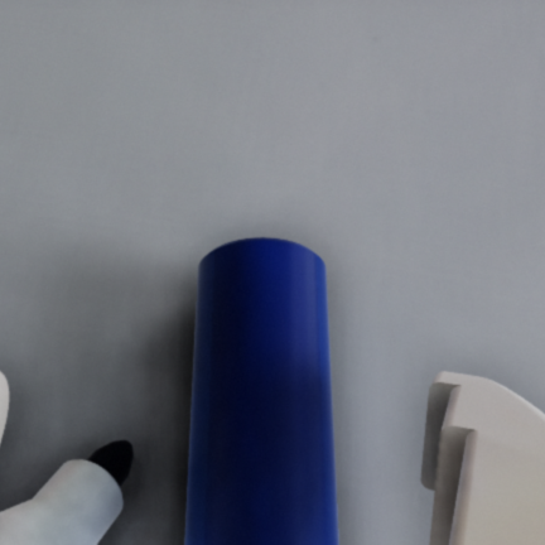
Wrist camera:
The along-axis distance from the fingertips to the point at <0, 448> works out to 0.5 cm.
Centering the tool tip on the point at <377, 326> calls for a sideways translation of 1.7 cm to the right.
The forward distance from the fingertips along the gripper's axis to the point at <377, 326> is 1.7 cm.
